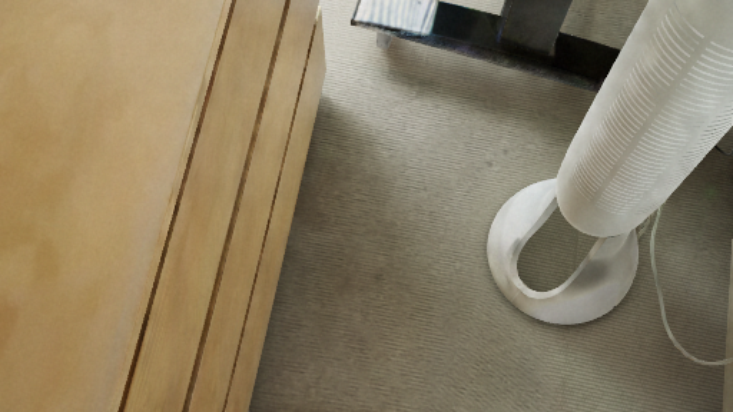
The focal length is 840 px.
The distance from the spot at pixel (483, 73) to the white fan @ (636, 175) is sixty-six centimetres.
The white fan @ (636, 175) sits ninety-four centimetres from the camera.
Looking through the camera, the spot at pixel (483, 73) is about one hundred fifty-six centimetres away.
